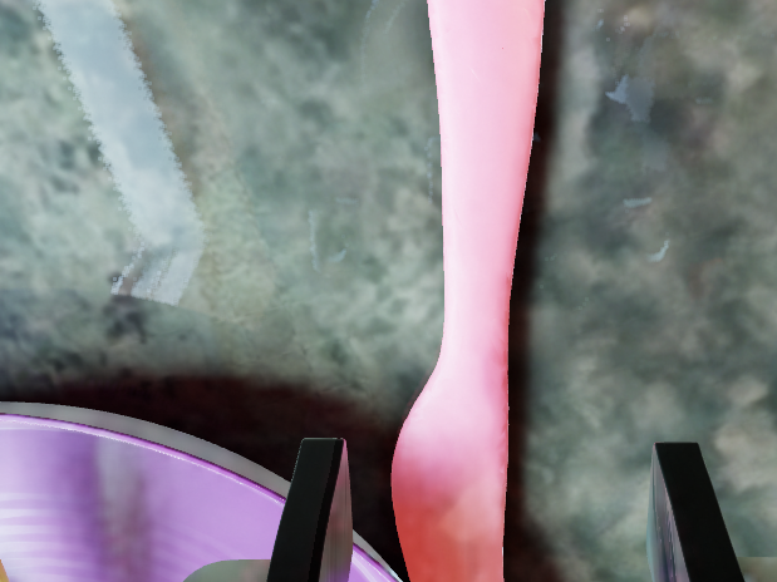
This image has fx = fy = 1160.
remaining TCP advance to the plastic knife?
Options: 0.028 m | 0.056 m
0.028 m
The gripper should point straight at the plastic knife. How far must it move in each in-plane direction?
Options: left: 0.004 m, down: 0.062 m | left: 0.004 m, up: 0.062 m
left: 0.004 m, up: 0.062 m
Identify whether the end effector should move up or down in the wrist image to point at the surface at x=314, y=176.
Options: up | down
up
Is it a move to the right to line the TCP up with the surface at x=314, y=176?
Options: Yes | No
No
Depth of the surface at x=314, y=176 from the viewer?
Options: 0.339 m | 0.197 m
0.197 m
